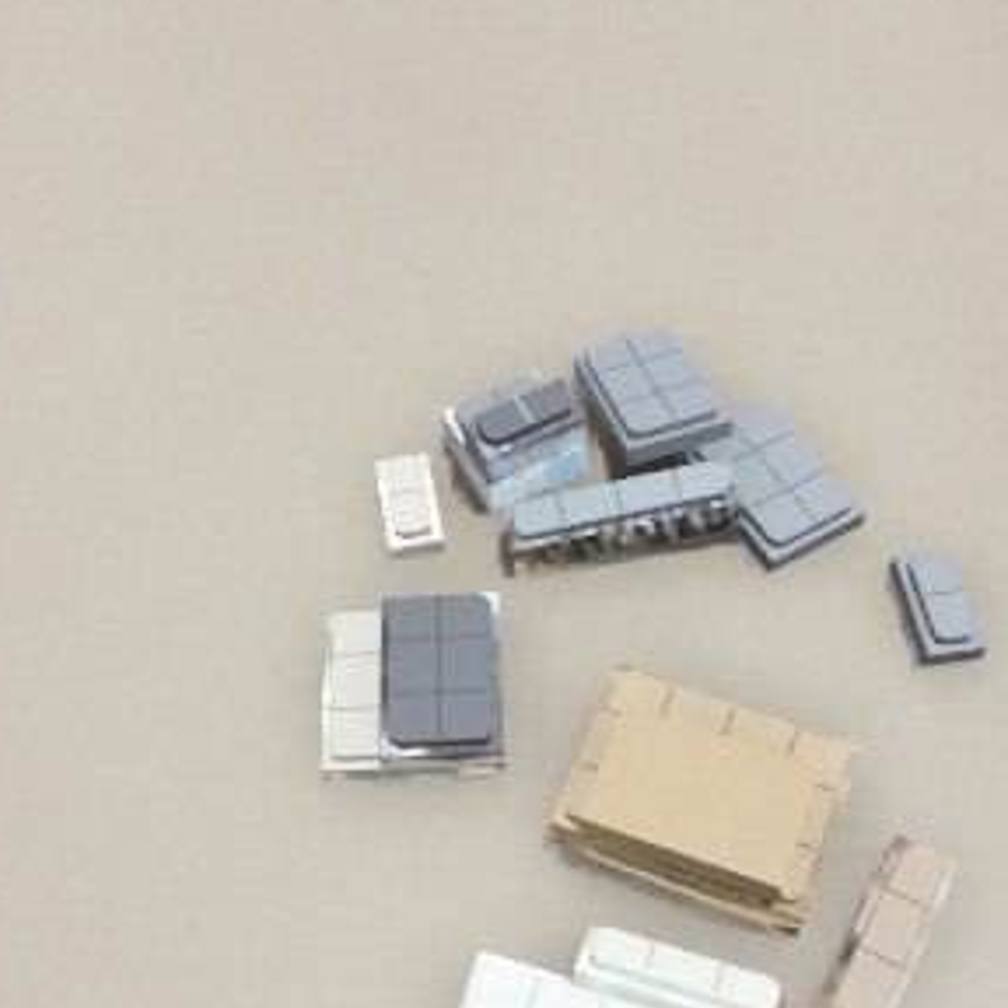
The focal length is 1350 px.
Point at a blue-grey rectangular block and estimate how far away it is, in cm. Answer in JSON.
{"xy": [771, 467], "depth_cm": 19.1}
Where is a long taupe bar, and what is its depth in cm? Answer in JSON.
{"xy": [873, 971], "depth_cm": 15.4}
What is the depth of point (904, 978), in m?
0.15
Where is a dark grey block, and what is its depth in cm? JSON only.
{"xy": [439, 729], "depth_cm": 17.0}
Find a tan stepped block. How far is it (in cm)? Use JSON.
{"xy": [638, 785], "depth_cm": 15.9}
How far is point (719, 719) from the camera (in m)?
0.17
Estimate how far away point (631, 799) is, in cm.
15.8
